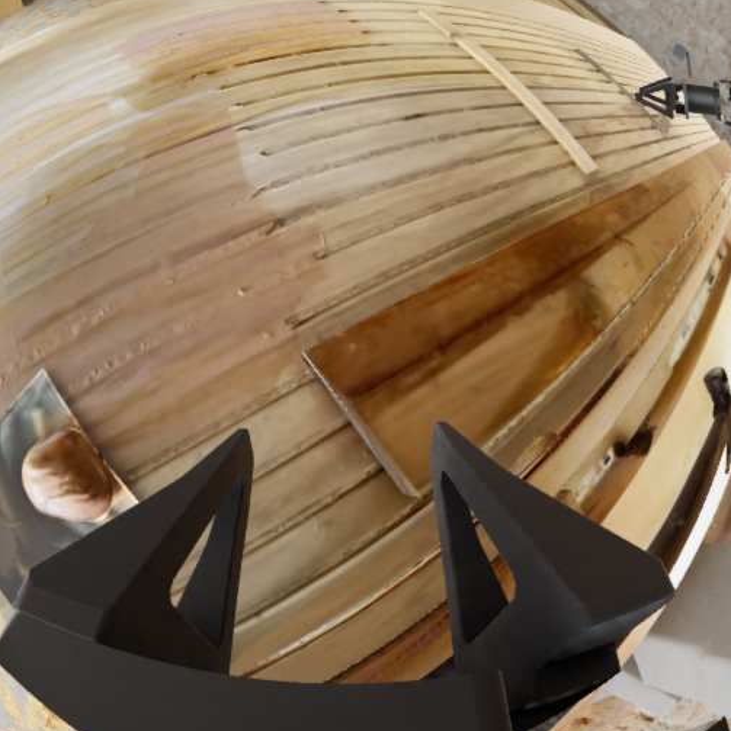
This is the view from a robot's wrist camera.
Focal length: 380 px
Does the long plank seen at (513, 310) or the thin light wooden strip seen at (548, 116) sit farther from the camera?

Probably the thin light wooden strip.

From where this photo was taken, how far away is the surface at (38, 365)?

Roughly 15.6 cm.

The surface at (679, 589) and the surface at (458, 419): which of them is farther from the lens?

Farther: the surface at (679, 589)

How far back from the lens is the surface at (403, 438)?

Looks like 18.0 cm.

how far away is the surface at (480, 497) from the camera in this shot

Maybe 7.4 cm.

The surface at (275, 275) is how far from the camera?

Estimated at 20.8 cm.

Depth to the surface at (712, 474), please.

24.5 cm from the camera.

